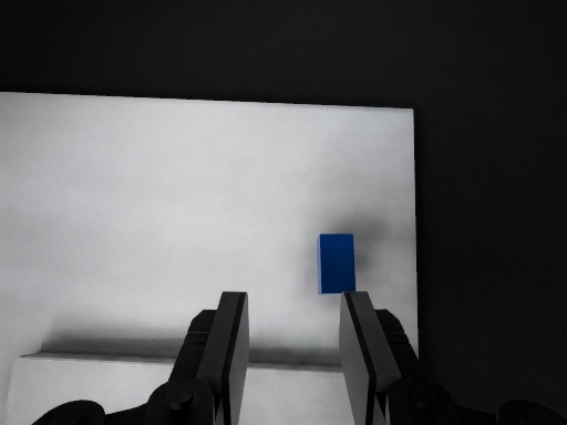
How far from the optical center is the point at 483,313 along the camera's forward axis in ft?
0.59

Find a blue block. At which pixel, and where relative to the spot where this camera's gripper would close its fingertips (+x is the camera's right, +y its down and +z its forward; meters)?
[334,250], offset (0.015, -0.020, 0.033)

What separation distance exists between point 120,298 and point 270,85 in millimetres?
116

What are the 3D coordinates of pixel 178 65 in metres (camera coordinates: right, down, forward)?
(-0.050, -0.070, 0.204)

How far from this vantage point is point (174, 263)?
0.18m

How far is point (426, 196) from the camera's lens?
190 mm

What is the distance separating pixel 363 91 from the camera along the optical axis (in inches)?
7.90

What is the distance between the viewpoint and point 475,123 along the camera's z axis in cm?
19.7

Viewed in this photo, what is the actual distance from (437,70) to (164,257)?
152mm

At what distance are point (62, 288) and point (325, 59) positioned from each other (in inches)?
6.10

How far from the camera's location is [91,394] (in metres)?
0.15

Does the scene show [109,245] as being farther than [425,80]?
No

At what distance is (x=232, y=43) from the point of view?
8.12 inches

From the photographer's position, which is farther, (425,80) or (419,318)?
(425,80)

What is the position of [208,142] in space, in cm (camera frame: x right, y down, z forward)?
(-3.3, -3.1, 18.9)

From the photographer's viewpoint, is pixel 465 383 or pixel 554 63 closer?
pixel 465 383

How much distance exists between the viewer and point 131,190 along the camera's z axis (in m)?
0.18

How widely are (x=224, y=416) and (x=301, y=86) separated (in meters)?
0.15
